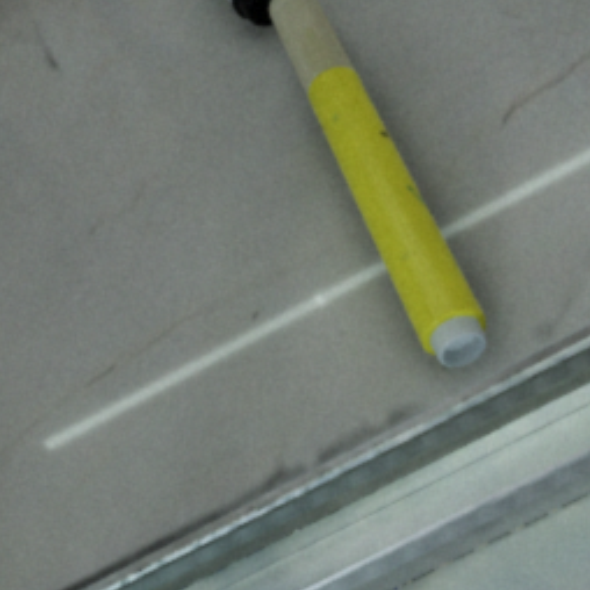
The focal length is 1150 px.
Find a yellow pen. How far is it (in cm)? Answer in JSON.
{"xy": [331, 96], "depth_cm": 30.6}
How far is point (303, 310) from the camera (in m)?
0.293
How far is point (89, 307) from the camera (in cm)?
32.2
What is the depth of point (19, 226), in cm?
35.1
